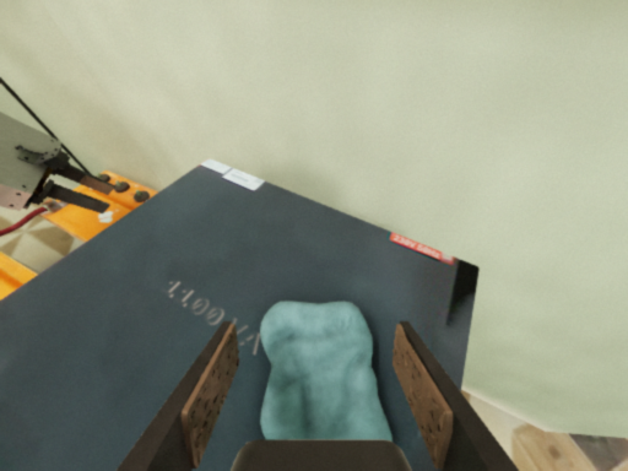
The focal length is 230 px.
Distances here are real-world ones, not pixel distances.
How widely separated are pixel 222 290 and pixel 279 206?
0.106 metres

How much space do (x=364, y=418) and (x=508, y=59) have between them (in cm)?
25.5

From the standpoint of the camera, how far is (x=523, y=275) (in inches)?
11.28

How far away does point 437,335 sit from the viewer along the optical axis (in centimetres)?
17.4

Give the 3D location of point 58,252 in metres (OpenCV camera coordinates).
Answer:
(-1.055, 0.068, 0.951)

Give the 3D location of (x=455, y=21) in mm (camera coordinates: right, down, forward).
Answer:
(99, -150, 161)

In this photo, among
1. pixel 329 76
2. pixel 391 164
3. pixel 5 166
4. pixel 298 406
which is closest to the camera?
pixel 298 406

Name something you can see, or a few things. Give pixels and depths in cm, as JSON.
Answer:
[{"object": "dark red cable", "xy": [3, 233], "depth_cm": 53.6}]

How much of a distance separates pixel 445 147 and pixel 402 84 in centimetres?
7.2

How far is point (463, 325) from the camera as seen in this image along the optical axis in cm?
17.8

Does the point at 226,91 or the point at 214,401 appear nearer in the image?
the point at 214,401

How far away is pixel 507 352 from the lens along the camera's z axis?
0.426 metres

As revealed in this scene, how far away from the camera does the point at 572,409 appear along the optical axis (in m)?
0.470

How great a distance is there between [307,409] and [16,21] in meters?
0.703

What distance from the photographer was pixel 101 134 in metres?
0.531

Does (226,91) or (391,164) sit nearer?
(391,164)

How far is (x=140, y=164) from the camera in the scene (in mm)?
554

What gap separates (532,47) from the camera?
0.153 m
